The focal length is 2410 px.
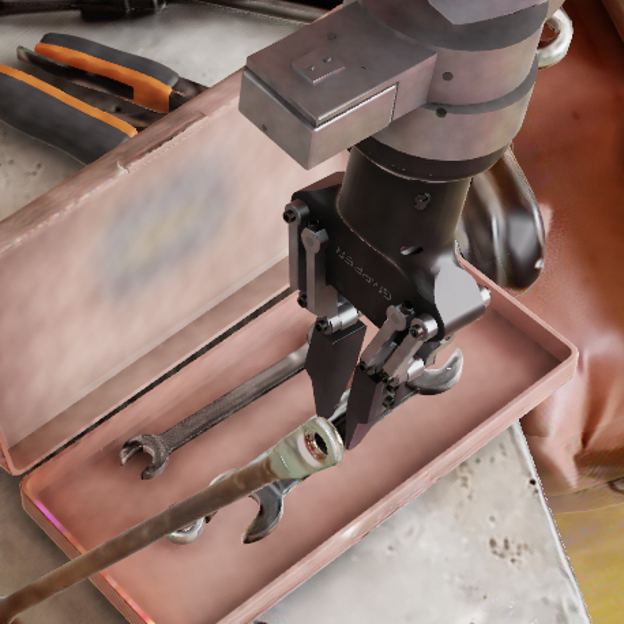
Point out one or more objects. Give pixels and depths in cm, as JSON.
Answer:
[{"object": "grey open end wrench", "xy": [273, 373], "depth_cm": 112.6}]

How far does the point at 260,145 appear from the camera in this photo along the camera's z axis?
1111mm

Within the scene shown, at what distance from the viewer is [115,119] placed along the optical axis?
1200mm

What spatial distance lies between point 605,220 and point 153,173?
1.792 ft

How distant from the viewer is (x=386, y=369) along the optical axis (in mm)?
986

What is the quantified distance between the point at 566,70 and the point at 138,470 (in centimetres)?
60.9

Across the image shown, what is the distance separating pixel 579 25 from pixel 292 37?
2.594 ft

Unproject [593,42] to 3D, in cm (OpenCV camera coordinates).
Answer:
(19.0, -18.2, 161.7)

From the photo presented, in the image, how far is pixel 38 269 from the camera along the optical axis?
3.459ft

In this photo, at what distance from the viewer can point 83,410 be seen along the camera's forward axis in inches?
43.21

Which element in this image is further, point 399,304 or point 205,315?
point 205,315

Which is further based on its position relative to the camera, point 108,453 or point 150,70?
point 150,70

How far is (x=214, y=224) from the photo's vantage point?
111.4cm

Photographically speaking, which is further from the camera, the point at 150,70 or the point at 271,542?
the point at 150,70

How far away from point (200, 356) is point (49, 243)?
104 millimetres

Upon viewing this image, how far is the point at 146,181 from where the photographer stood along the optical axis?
3.522 feet

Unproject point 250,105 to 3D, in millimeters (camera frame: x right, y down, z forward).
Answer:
(-22, -74, 862)

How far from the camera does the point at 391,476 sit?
1.101 metres
